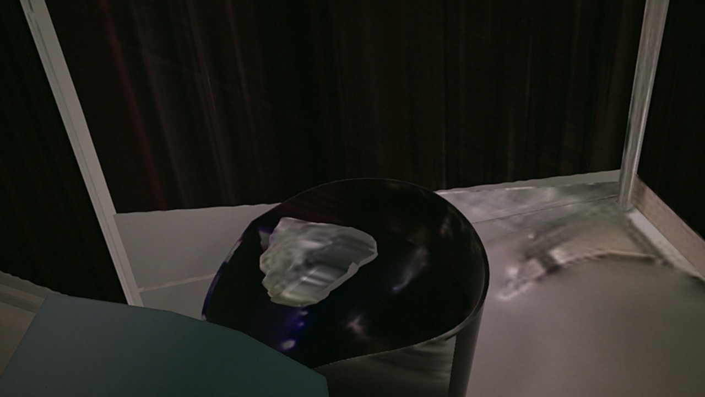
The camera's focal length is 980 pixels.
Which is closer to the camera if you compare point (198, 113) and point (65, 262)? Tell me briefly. Point (198, 113) is the nearer one.
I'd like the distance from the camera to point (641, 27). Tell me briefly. Close to 126.0 cm.
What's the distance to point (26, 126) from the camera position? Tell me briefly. Approximately 104.8 cm.
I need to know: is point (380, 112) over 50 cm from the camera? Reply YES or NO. YES.
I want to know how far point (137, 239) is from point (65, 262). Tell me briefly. It comes to 15.2 cm.
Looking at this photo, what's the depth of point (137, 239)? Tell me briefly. Roughly 111.3 cm.
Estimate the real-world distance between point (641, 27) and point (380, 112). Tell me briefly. I get 37.4 cm.
